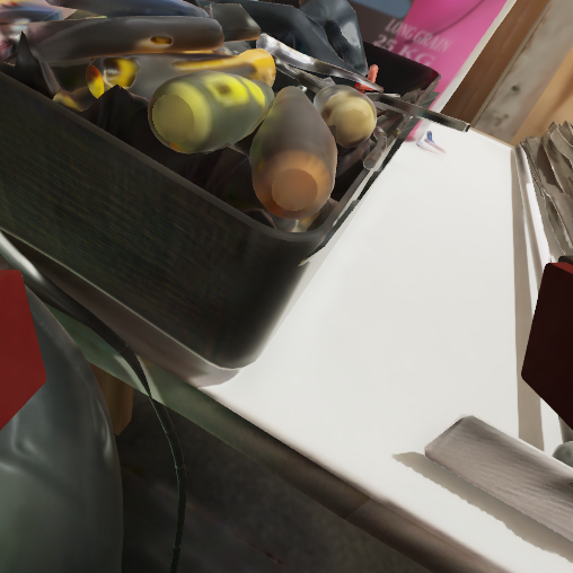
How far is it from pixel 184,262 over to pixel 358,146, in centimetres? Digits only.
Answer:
13.1
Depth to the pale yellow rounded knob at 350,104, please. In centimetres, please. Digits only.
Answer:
20.1
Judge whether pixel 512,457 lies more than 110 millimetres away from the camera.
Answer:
yes
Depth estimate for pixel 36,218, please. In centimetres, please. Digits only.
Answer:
18.0
